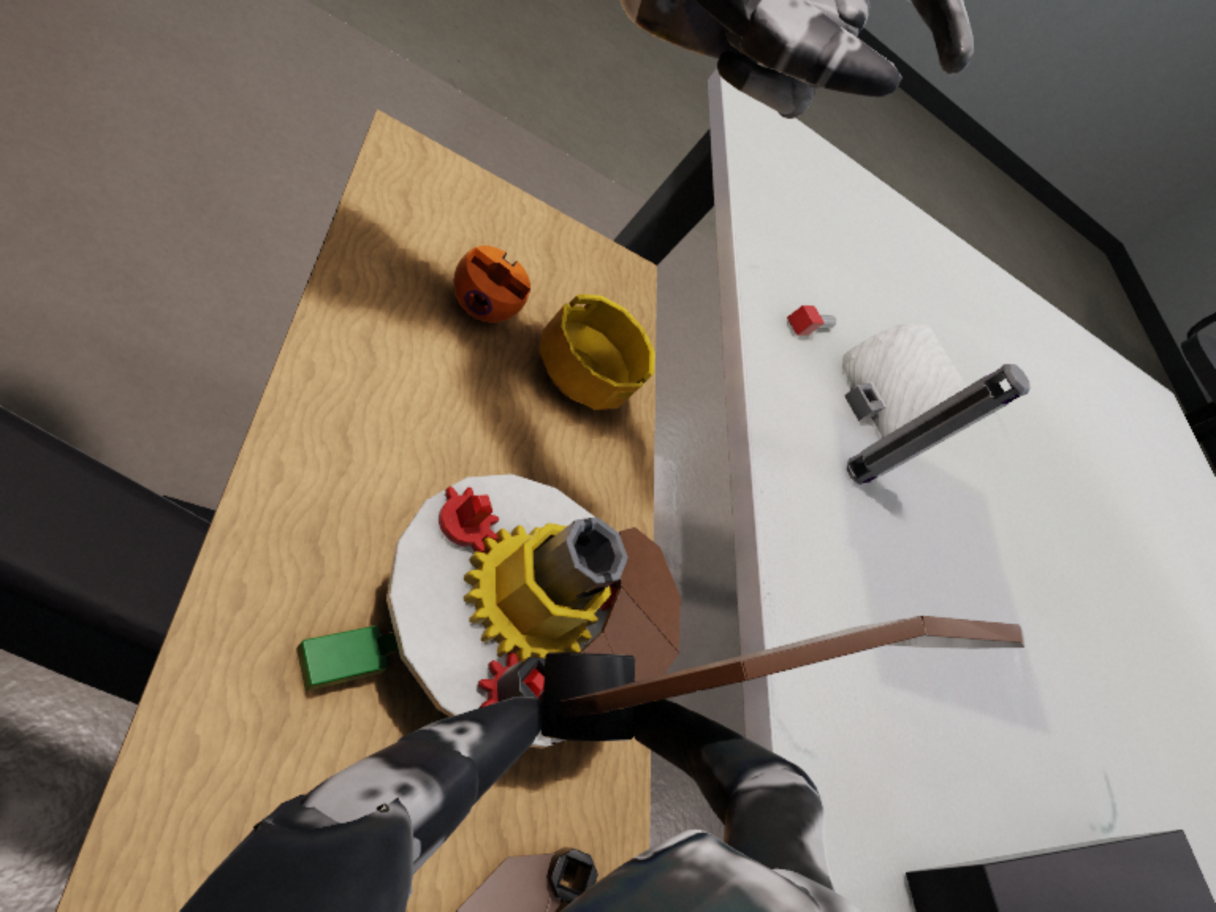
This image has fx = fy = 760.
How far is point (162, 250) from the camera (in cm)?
113.5
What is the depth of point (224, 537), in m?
0.336
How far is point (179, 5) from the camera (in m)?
1.388
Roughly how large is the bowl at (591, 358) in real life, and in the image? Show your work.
True size ≈ 6.8 cm
Edges: (556, 313), (634, 391)
Apparent size = sqrt((634 - 556)^2 + (391 - 313)^2) = 110 px
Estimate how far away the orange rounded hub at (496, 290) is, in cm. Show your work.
True size ≈ 4.6 cm
Edges: (462, 256), (517, 311)
Apparent size = sqrt((517 - 462)^2 + (311 - 256)^2) = 78 px
Distance from the camera = focal length * true size / apparent size = 760 * 4.6 / 78 = 44.8 cm
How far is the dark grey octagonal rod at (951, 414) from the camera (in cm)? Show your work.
True size ≈ 11.3 cm
Edges: (848, 473), (1025, 373)
Apparent size = sqrt((1025 - 848)^2 + (473 - 373)^2) = 203 px
Distance from the camera = focal length * true size / apparent size = 760 * 11.3 / 203 = 42.3 cm
